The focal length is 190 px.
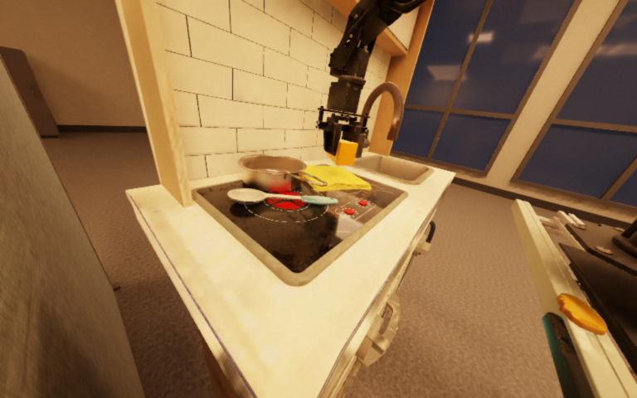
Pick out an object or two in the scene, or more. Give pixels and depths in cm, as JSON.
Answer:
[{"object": "silver pot", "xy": [255, 176], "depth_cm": 24.3}, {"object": "cheese wedge", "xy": [347, 149], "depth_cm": 29.4}, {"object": "spoon", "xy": [251, 195], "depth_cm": 23.0}]

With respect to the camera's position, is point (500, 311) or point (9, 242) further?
point (500, 311)

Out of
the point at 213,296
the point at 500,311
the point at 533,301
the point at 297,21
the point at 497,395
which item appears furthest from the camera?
the point at 533,301

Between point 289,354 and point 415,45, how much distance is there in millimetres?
717

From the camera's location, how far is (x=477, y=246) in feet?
4.552

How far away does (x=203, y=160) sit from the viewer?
269mm

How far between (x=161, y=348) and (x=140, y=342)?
0.251ft

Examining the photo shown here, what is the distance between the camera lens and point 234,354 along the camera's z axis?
0.093m

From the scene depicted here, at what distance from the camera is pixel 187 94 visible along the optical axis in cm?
22.7

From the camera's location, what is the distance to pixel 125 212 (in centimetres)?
119.9

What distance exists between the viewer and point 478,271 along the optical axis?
1141 mm

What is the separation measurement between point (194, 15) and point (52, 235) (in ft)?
1.267

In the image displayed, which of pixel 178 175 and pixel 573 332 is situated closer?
pixel 573 332

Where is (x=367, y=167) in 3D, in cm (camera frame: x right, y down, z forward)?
(15.1, -9.7, 57.2)

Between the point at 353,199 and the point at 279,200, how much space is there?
0.348ft

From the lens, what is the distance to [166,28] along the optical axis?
194 millimetres

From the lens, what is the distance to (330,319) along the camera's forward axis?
0.375 ft

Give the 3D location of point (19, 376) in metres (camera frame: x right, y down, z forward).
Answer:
(-0.189, 0.112, 0.119)
